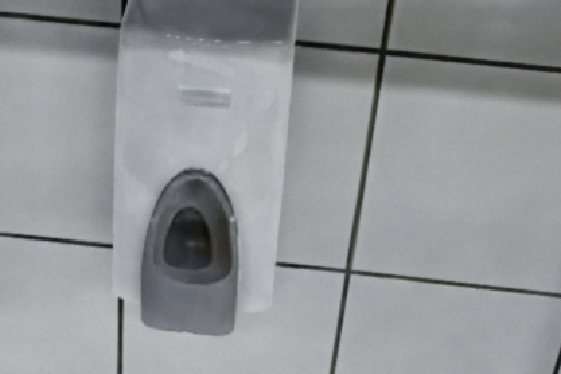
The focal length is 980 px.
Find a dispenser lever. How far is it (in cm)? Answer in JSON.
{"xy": [183, 299], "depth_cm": 76.5}
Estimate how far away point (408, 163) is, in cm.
80.7
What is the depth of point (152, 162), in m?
0.724
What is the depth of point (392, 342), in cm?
90.3
